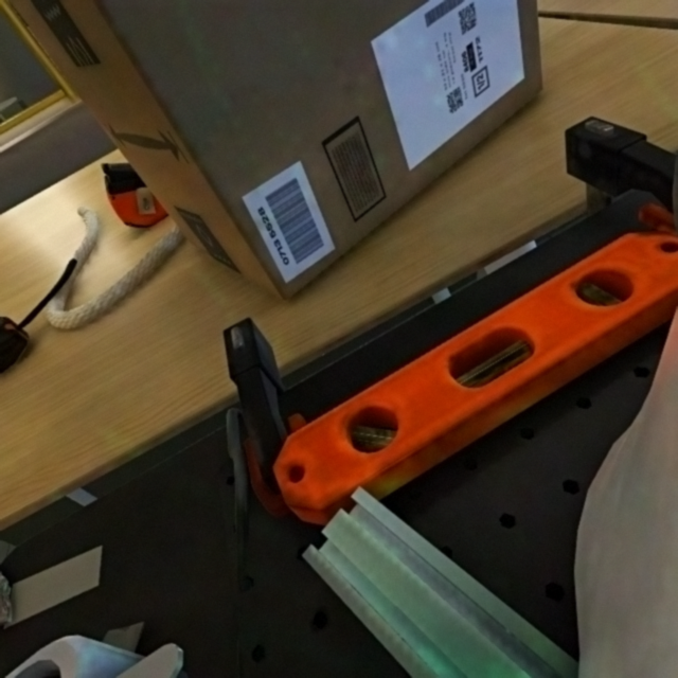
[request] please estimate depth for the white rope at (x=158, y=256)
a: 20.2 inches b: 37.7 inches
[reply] a: 20.2 inches
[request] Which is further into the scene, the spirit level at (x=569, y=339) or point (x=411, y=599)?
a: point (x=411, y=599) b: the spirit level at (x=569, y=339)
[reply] b: the spirit level at (x=569, y=339)
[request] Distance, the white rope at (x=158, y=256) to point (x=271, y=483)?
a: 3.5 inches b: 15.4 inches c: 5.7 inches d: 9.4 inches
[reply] b: 15.4 inches
